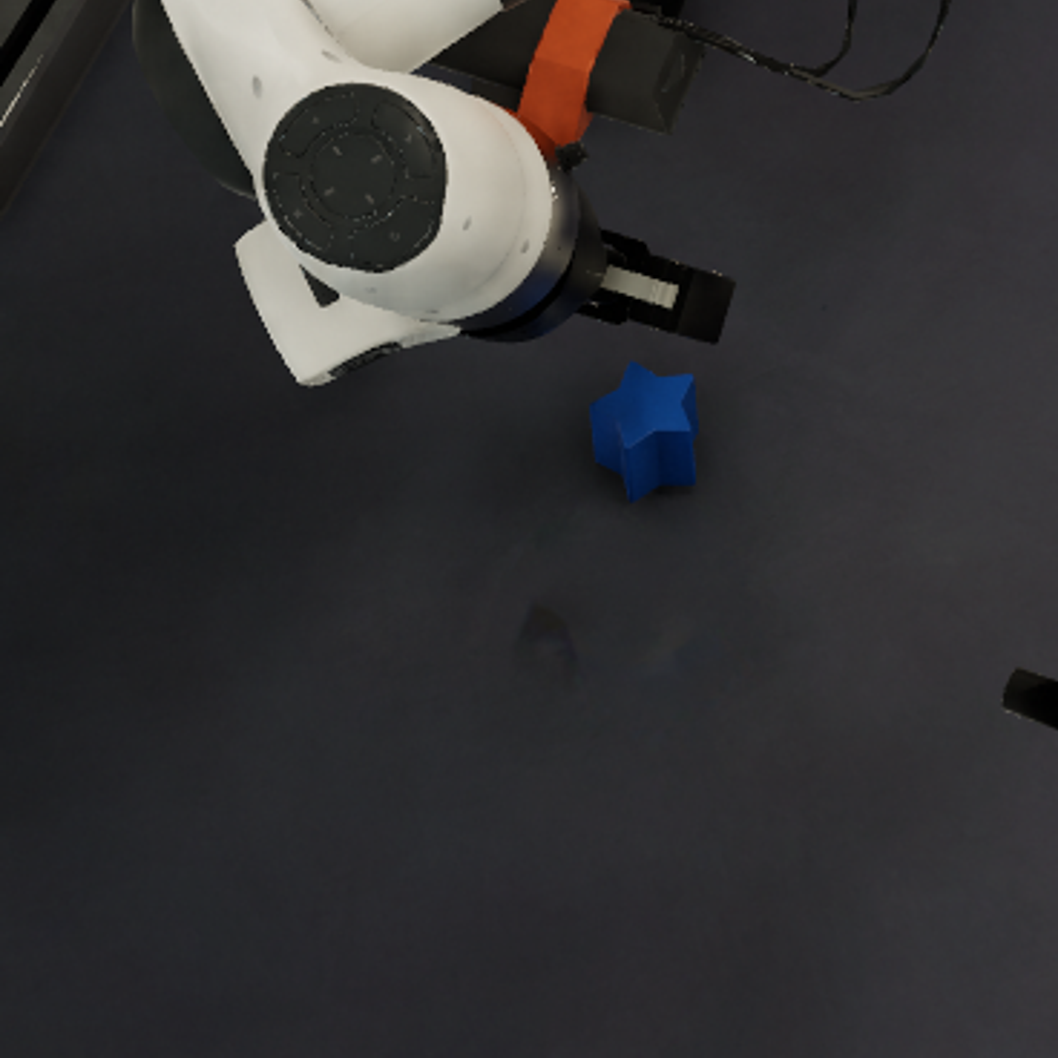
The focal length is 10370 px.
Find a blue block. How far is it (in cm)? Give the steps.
Location: (645, 458)
Edge pixels: (639, 365), (650, 491)
Apparent span = √((650 - 639)² + (491 - 365)²) = 126 px
Actual span ≈ 5.2 cm
Depth = focal length · actual span / apparent span = 10370 · 5.2 / 126 = 428.0 cm
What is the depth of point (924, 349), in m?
4.245
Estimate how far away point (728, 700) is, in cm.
413.7
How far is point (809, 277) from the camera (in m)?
4.267
